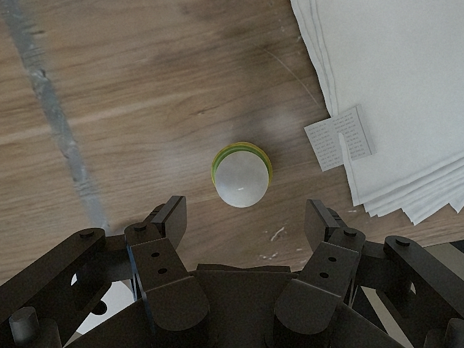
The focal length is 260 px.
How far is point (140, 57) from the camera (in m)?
0.239
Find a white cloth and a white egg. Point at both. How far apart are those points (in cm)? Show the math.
White cloth: pixel (396, 66), depth ~ 23.1 cm
White egg: pixel (243, 178), depth ~ 19.0 cm
Difference across the image ~ 16.9 cm
Depth difference = 23.1 - 19.0 = 4.1 cm
Total distance = sqrt(difference across the image**2 + depth difference**2) = sqrt(16.9**2 + 4.1**2) = 17.4 cm
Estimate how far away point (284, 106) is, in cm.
24.8
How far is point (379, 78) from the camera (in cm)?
23.3
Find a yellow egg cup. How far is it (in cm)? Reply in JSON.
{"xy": [254, 147], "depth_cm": 22.1}
